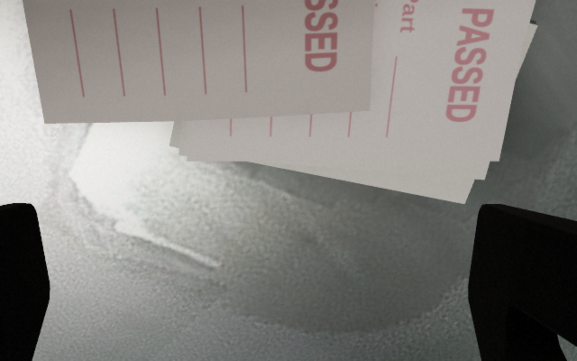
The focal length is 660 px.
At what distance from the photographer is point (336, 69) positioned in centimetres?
18.1

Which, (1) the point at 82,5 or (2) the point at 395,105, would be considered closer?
(1) the point at 82,5

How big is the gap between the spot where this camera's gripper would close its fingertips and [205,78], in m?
0.099

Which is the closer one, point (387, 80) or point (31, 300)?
point (31, 300)

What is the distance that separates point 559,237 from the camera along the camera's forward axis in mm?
60

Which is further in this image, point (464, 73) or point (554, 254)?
point (464, 73)

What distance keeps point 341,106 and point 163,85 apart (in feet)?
0.161

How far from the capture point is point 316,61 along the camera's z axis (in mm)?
179

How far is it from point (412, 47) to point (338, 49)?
21mm

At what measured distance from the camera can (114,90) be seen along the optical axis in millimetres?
177

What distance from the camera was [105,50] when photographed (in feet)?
0.567

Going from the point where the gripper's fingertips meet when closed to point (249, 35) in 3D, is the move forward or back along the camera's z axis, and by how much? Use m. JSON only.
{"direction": "forward", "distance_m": 0.086}

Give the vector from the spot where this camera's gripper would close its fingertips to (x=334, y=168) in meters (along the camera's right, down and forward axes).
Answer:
(0.018, -0.013, 0.112)

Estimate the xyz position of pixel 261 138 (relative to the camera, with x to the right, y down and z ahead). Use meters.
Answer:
(-0.008, -0.012, 0.189)

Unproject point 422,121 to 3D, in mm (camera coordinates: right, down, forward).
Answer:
(39, -17, 193)

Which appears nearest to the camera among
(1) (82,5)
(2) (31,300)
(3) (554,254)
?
(3) (554,254)

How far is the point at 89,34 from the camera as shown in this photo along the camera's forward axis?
0.561 feet

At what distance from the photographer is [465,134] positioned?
0.645 ft

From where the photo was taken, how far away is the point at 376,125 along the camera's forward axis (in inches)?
7.55

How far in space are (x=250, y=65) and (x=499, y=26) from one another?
70mm

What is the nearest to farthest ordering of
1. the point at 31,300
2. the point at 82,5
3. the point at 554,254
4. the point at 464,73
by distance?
the point at 554,254 → the point at 31,300 → the point at 82,5 → the point at 464,73

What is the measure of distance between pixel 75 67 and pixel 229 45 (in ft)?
0.135

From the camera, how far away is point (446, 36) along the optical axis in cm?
18.3

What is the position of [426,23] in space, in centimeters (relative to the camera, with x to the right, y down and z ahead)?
(3.8, -4.3, 18.1)

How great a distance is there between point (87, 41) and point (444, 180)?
112 mm

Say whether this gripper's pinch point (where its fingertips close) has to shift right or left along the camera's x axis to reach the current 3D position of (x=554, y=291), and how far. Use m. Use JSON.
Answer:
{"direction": "right", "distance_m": 0.029}
